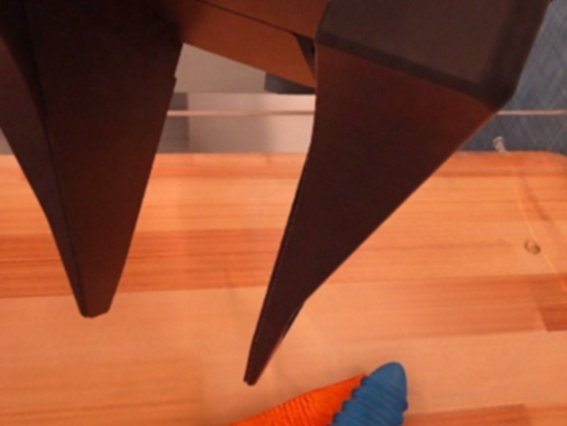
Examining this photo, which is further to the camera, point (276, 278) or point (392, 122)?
point (276, 278)

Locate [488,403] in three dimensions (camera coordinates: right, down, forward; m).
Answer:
(0.080, 0.074, 0.221)

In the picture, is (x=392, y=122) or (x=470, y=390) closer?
(x=392, y=122)

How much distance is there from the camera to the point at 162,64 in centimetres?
15.6

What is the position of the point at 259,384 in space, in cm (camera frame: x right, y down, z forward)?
(-0.9, 6.4, 21.5)

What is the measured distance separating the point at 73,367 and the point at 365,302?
0.117m

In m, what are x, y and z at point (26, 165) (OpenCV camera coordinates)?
(-0.053, -0.010, 0.123)

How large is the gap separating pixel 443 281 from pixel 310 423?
96mm

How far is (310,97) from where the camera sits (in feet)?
2.722

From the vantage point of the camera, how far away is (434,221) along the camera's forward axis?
27.7cm

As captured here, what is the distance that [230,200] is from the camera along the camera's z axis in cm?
27.0

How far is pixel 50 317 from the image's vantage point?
223mm

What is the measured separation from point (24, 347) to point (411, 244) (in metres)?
0.166

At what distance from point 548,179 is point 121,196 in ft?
0.783

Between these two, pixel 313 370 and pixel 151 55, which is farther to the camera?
pixel 313 370

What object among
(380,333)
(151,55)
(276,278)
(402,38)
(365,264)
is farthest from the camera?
(365,264)

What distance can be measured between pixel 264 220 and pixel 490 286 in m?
0.106

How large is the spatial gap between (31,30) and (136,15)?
0.128 feet

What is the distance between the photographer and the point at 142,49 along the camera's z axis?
0.142 meters

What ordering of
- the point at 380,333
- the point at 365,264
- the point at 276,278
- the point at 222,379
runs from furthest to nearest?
the point at 365,264 → the point at 380,333 → the point at 222,379 → the point at 276,278

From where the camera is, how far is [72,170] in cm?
12.5

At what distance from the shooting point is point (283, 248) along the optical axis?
11.2 cm

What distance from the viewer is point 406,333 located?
0.236 m
